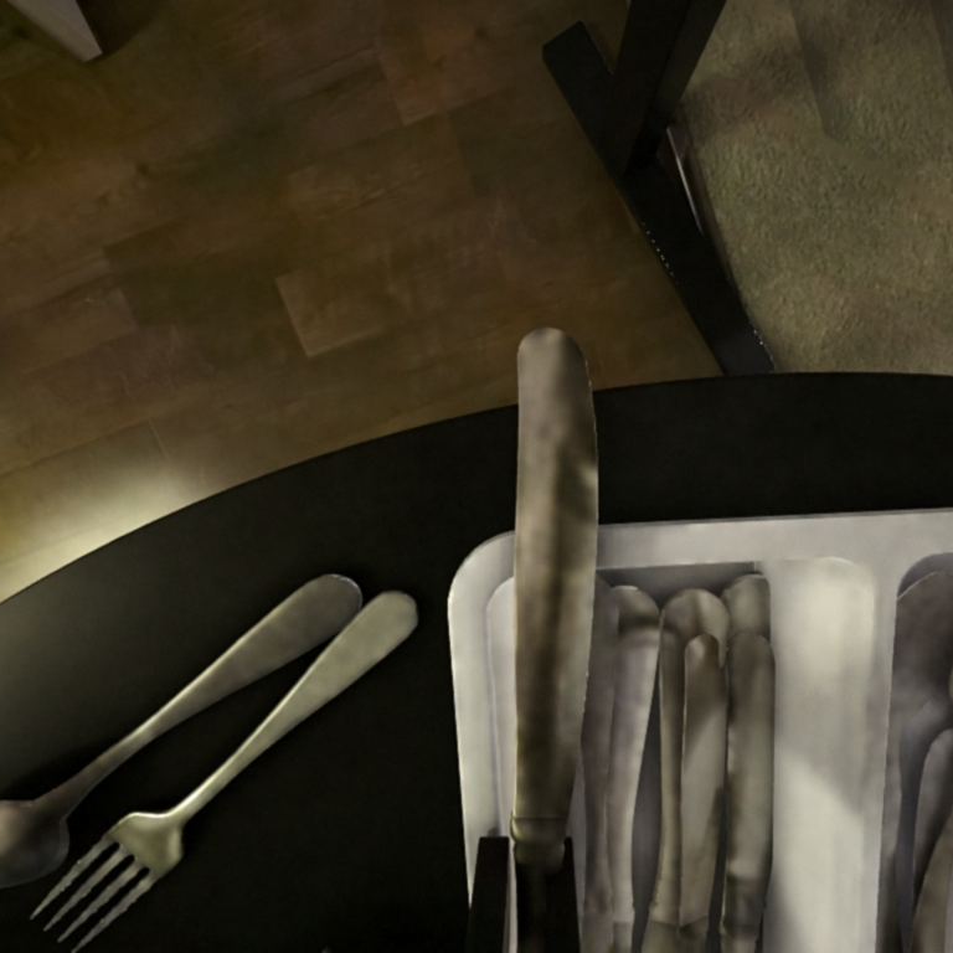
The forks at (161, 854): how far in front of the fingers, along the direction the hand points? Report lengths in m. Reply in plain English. About 0.043 m, forward only.
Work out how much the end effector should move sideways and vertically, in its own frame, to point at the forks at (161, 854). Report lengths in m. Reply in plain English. Move 0.126 m left and 0.039 m down.
